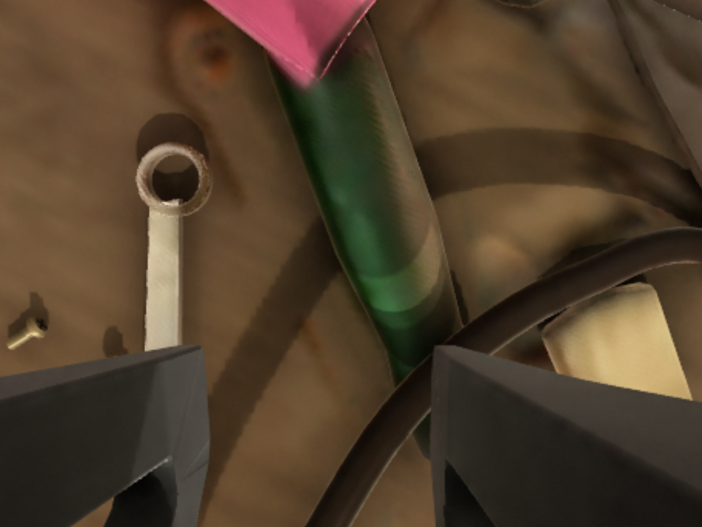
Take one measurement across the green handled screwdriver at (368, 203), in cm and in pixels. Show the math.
Real size ≈ 1.9 cm
Endpoints: (323, 219), (424, 184)
Apparent size = √((424 - 323)² + (219 - 184)²) = 107 px
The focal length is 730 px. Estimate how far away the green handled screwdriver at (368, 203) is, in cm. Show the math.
Depth = focal length · real size / apparent size = 730 · 1.9 / 107 = 13.0 cm
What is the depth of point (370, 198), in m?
0.123
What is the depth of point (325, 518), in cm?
11.5
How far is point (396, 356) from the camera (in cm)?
12.8
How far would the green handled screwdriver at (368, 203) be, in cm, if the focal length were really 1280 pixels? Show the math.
Depth = focal length · real size / apparent size = 1280 · 1.9 / 107 = 22.7 cm
